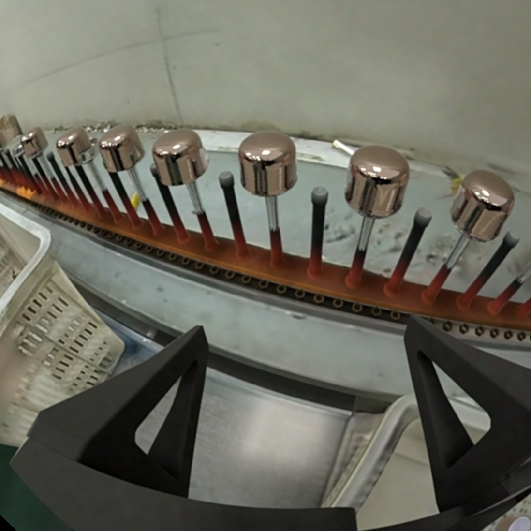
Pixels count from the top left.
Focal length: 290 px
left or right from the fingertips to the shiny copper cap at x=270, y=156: Left.
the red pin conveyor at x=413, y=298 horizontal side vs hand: Right.
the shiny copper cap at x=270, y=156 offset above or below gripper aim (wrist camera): 1.8 in up.
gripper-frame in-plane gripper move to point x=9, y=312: 13.6 in left; 3.7 in down.
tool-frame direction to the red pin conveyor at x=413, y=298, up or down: Down.
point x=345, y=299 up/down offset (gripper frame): 5.5 in down.
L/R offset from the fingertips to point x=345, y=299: 2.3 in right.
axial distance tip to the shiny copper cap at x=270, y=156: 5.9 in.
